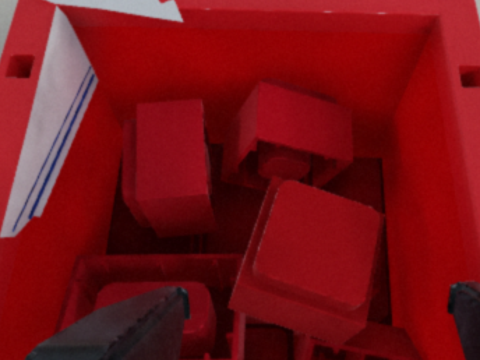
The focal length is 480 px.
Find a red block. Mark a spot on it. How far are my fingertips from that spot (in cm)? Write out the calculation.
Where the fingertips would meet: at (311, 315), depth ≈ 7.4 cm
Red block: at (302, 267), depth ≈ 10.9 cm
Forward = object depth - fingertip depth = 10.9 - 7.4 = 3.5 cm
Right of the fingertips ≈ 0.0 cm
Down from the fingertips ≈ -0.2 cm
Total distance = √(forward² + right² + down²) = √(3.5² + 0.0² + (-0.2)²) = 3.5 cm
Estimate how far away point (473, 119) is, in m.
0.112
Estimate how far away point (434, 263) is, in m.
0.126
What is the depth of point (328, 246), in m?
0.113
